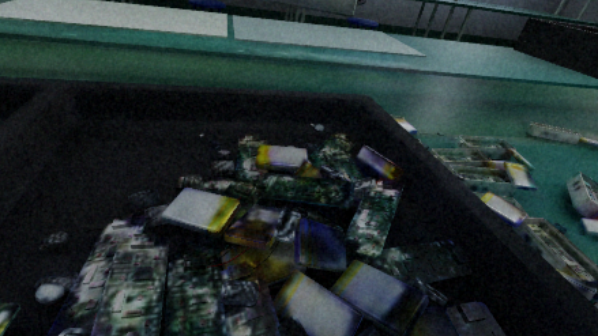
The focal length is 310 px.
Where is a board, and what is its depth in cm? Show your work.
Location: (315, 191)
Opposite edges: (264, 172), (353, 198)
Size in the image = sqrt((353 - 264)^2 + (198 - 172)^2) = 93 px
True size: about 4.9 cm
Depth = focal length * true size / size in the image = 310 * 4.9 / 93 = 16.3 cm
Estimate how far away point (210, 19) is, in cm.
73.3
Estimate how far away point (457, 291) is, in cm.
13.5
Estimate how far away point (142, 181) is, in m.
0.167
